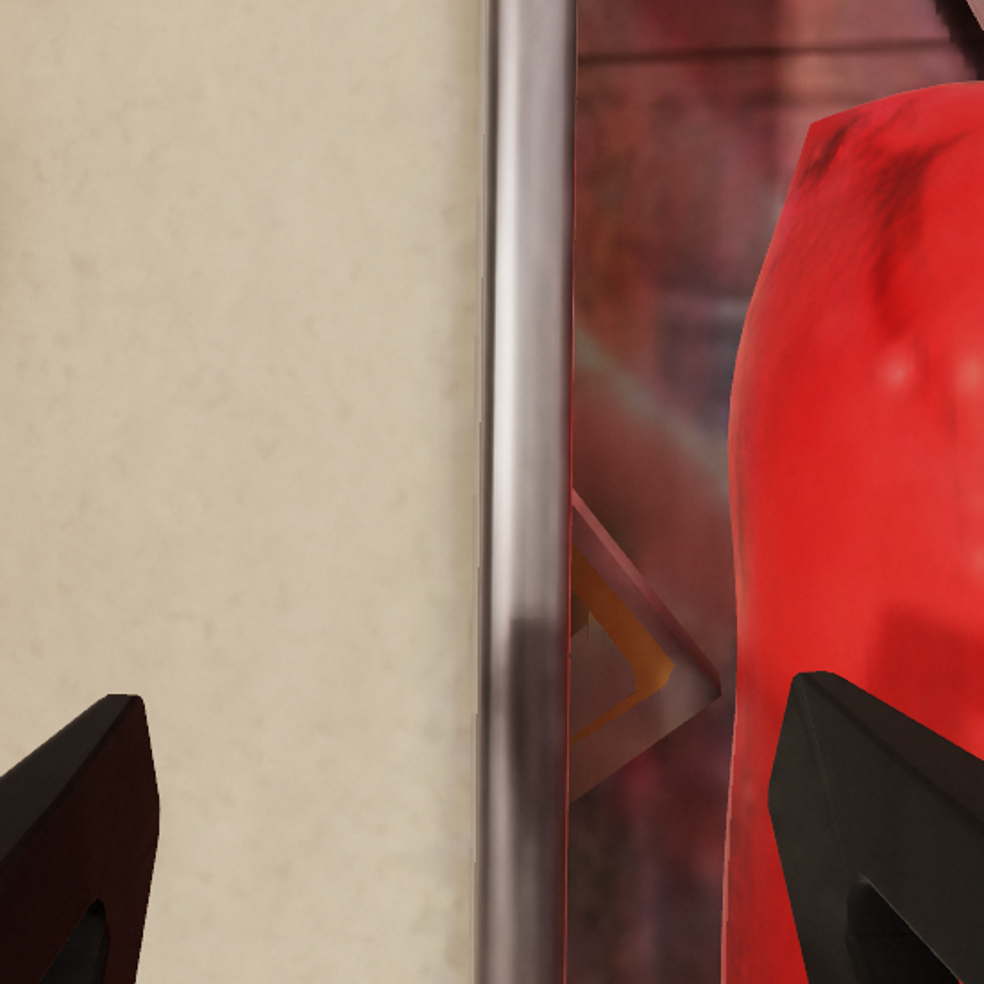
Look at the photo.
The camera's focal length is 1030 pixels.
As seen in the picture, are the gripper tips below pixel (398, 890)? No.
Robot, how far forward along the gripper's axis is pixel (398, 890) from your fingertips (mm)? It's 59 mm.
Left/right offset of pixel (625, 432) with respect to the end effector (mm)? Best guess: 65 mm to the right.
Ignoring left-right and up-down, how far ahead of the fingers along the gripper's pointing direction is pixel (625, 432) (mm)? About 231 mm along the axis.
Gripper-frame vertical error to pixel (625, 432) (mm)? You'd move 91 mm down.
